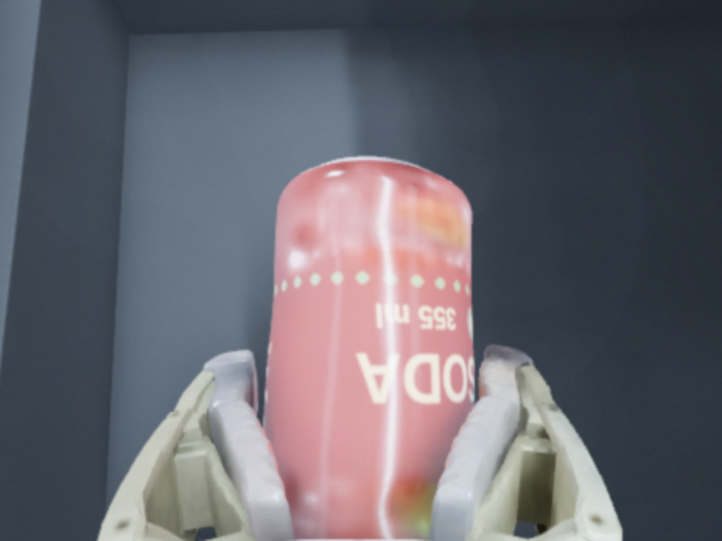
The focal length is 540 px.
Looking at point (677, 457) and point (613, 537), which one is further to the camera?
point (677, 457)

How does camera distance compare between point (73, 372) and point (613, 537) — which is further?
point (73, 372)

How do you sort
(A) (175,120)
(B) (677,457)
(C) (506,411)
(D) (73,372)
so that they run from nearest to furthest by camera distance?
(C) (506,411) < (D) (73,372) < (B) (677,457) < (A) (175,120)

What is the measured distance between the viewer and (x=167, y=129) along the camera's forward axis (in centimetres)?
31.2

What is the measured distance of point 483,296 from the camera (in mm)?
296

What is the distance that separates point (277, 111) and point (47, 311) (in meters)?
0.167

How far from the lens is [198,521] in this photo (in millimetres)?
143

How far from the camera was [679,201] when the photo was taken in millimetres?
316

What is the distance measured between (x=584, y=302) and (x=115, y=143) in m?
0.270

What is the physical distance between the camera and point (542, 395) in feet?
0.484

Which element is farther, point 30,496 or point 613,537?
point 30,496

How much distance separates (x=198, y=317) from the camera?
0.286 metres

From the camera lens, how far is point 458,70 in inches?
13.04

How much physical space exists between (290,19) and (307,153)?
8.6 cm

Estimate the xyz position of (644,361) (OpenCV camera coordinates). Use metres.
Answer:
(0.152, 0.048, 0.291)

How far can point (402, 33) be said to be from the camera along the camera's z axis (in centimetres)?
33.6

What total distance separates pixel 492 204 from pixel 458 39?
113 mm

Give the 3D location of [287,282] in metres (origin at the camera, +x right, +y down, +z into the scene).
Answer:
(-0.022, 0.003, 0.163)

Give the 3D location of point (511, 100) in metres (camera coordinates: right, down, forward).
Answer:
(0.093, -0.105, 0.328)

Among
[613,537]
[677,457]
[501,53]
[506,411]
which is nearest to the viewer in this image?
[613,537]

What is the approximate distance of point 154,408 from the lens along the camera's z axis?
0.274m

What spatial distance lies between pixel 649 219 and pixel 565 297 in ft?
0.238

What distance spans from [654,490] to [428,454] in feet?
0.647
